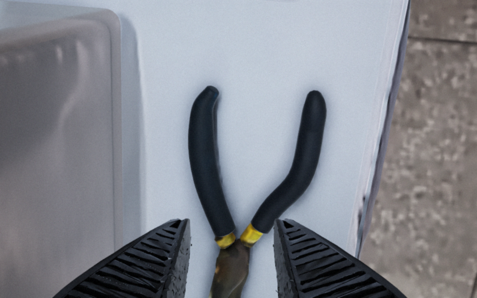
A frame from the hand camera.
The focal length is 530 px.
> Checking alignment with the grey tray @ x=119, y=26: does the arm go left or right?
left
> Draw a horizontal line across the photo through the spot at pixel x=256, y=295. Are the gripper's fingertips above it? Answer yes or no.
Yes.
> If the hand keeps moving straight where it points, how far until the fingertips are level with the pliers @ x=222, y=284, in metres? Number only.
0.050
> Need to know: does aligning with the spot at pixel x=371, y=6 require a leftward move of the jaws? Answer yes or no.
No.
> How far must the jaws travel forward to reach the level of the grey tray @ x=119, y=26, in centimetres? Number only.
8.7
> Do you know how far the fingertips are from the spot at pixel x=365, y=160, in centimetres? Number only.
8.6
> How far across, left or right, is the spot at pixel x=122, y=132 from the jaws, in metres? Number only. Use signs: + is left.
0.050
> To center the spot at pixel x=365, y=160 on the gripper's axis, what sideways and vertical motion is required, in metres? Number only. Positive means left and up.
(-0.056, -0.015)
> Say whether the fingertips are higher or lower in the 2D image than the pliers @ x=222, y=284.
Higher.
